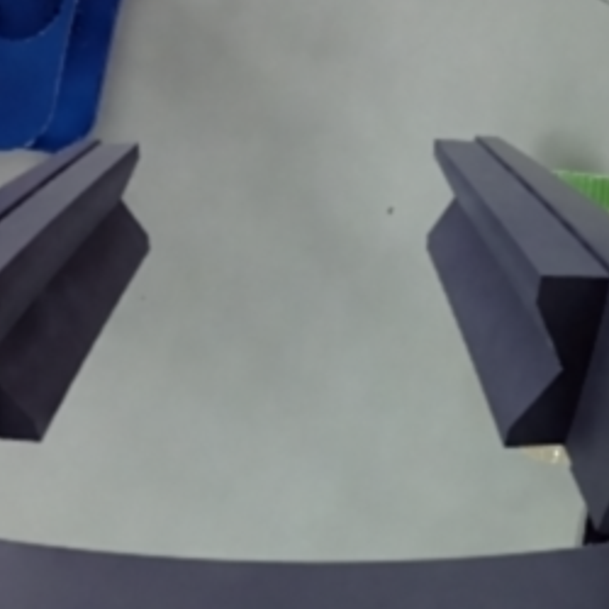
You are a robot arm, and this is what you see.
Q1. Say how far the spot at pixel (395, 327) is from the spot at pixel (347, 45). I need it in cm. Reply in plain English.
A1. The distance separating the spot at pixel (395, 327) and the spot at pixel (347, 45) is roughly 11.2 cm.

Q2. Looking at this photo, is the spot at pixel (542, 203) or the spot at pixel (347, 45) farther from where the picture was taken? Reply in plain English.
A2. Between the spot at pixel (542, 203) and the spot at pixel (347, 45), the object deeper in the scene is the spot at pixel (347, 45).

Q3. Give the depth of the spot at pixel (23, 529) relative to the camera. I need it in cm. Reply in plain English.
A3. From the lens, the spot at pixel (23, 529) is about 25.3 cm away.

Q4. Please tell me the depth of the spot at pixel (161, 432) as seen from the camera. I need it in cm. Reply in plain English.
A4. The camera depth at the spot at pixel (161, 432) is 24.4 cm.

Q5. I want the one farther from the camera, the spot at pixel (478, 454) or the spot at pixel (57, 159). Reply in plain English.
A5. Depth comparison of the spot at pixel (478, 454) and the spot at pixel (57, 159): the farther is the spot at pixel (478, 454).

